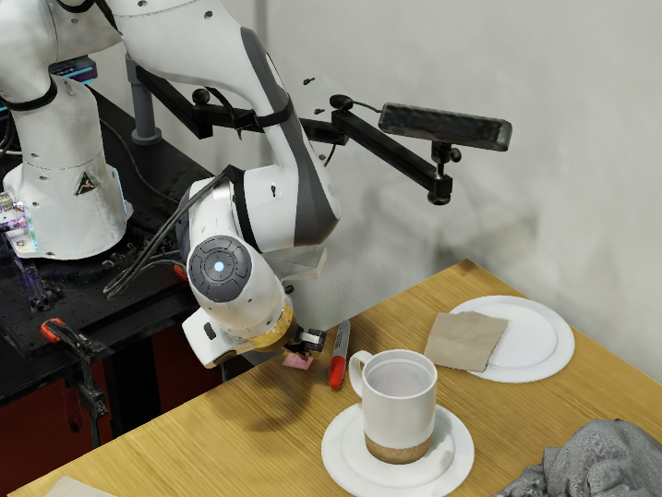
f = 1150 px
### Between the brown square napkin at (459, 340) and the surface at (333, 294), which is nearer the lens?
the brown square napkin at (459, 340)

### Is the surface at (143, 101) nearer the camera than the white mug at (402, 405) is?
nope

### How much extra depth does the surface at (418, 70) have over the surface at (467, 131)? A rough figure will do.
0.3 meters

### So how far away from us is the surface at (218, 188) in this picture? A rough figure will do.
1.3 meters

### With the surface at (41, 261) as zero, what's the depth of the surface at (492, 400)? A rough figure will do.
-0.2 meters

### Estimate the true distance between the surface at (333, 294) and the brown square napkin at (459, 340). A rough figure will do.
0.6 meters

